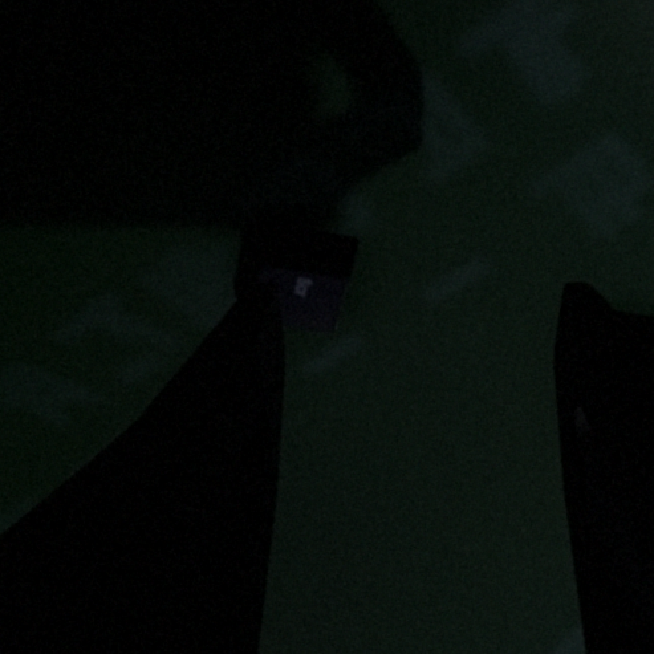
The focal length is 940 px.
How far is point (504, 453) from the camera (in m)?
0.19
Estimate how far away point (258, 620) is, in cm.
10.3
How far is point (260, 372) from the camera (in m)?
0.10
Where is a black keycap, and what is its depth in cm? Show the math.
Pixel: (325, 259)
Edge pixels: (285, 326), (304, 228)
Apparent size = √((304 − 285)² + (326 − 228)²) = 100 px
Actual size ≈ 1.7 cm
Depth = focal length × actual size ÷ apparent size = 940 × 1.7 ÷ 100 = 16.0 cm
